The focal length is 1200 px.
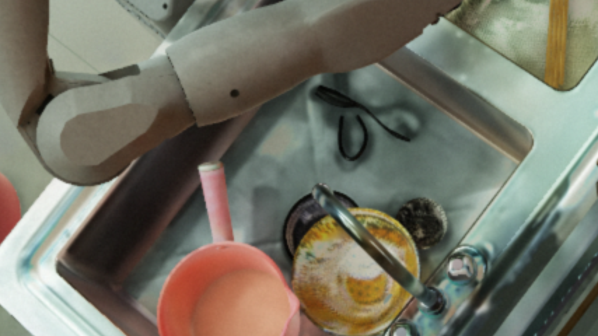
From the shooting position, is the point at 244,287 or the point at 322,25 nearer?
the point at 322,25

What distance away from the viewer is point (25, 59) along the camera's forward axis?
1.252 m

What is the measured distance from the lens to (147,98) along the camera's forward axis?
128.0 centimetres

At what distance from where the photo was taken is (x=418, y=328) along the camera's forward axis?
1.382 meters

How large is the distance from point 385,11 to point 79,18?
1335mm

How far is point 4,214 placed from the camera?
236.2cm

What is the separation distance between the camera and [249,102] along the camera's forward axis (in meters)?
1.323

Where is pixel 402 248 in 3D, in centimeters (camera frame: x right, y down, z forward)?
(13.8, 10.7, 160.5)

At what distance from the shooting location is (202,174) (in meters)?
1.564

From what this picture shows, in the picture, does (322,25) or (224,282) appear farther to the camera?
(224,282)

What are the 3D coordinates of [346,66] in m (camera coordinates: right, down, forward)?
(0.054, -0.114, 1.342)

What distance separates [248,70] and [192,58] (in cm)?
6.2

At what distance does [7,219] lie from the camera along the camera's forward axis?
237.4 centimetres

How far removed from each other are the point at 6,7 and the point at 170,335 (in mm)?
536

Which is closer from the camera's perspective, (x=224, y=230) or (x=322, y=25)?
(x=322, y=25)

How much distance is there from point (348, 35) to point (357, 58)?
1.29 inches

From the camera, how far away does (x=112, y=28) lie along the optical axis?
249.2 cm

